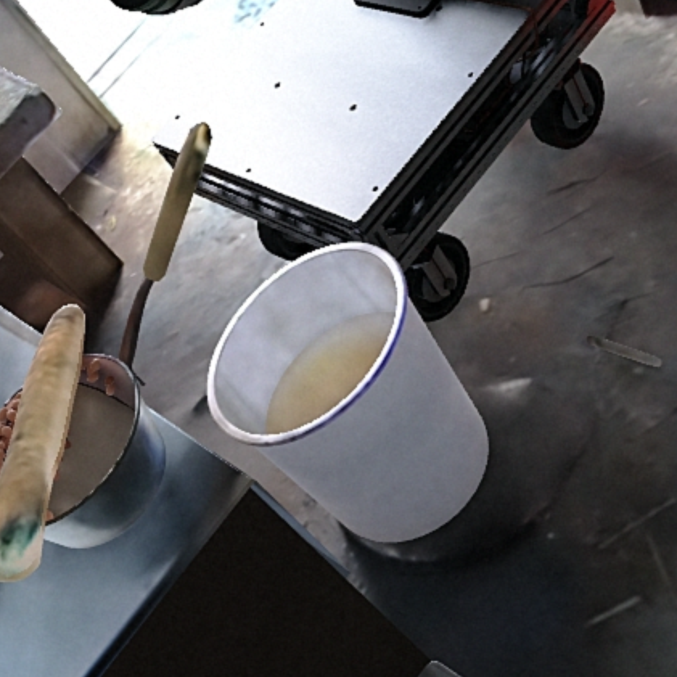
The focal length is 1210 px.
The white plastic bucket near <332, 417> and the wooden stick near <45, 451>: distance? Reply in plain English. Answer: I'd say 0.618 meters.
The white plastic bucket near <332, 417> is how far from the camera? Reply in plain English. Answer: That's 1.519 meters.
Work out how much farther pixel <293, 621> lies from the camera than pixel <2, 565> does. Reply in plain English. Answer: Roughly 0.179 meters.
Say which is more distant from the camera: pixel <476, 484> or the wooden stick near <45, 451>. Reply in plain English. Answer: Pixel <476, 484> is further away.
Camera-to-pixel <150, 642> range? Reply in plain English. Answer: That's 0.960 meters.
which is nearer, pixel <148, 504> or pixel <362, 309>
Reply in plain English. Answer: Should be pixel <148, 504>.
